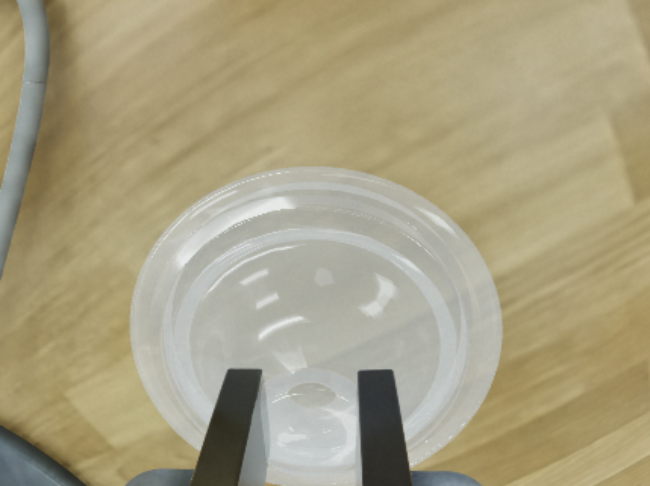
(1) The lamp power cord at (32,124) — depth in cm? Answer in JSON.
Solution: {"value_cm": 8.3}
(2) how far left right up down to get on the lamp power cord at (32,124)
Measure in cm. Answer in JSON. Count right and up as positive.
Solution: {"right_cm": -6.2, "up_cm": 6.0}
